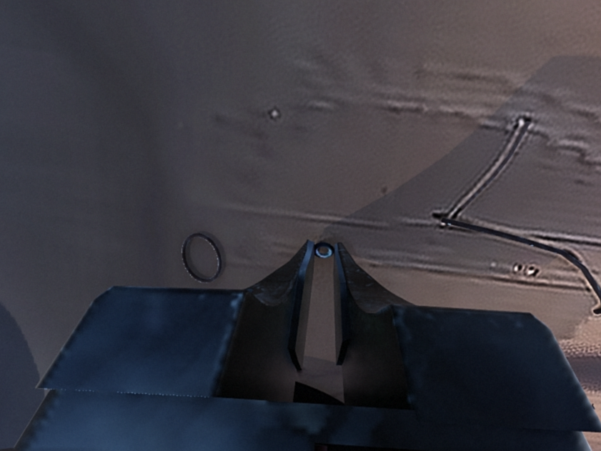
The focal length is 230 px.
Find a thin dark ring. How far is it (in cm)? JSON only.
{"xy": [189, 270], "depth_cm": 15.8}
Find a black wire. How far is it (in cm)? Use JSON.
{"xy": [504, 234], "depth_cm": 14.6}
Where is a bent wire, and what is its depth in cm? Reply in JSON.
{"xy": [496, 173], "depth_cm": 13.9}
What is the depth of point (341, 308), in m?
0.08
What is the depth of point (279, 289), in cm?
7.6
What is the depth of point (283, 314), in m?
0.06
